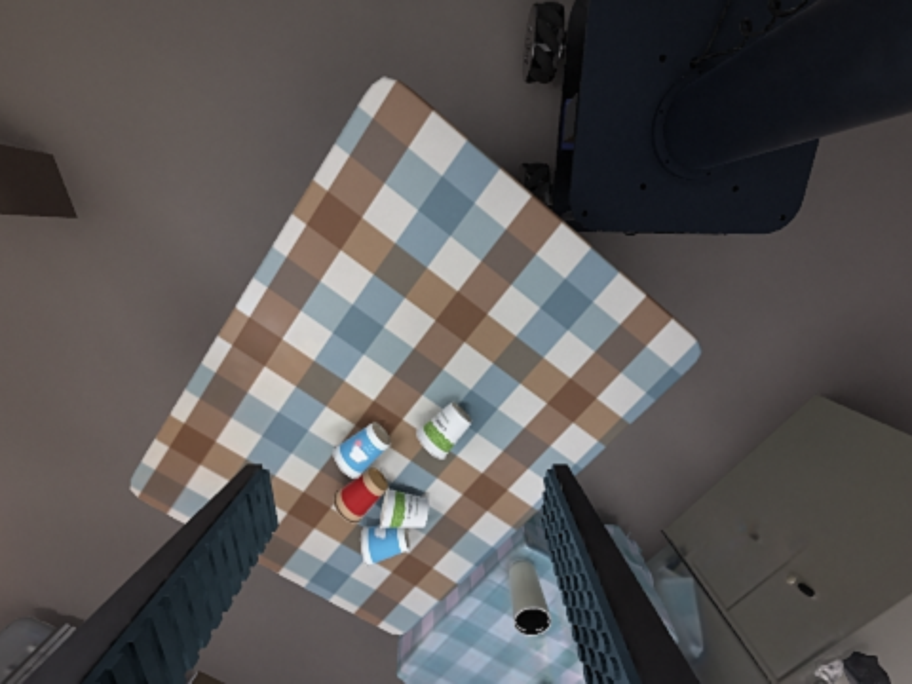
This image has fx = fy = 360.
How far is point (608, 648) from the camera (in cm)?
6.6
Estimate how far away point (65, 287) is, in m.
1.038
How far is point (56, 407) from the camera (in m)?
1.143
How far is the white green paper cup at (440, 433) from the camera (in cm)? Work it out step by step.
Real size ≈ 9.3 cm
Endpoints: (425, 449), (463, 411)
Apparent size = √((463 − 425)² + (449 − 411)²) = 54 px
Depth = focal length × real size ÷ apparent size = 360 × 9.3 ÷ 54 = 62.0 cm
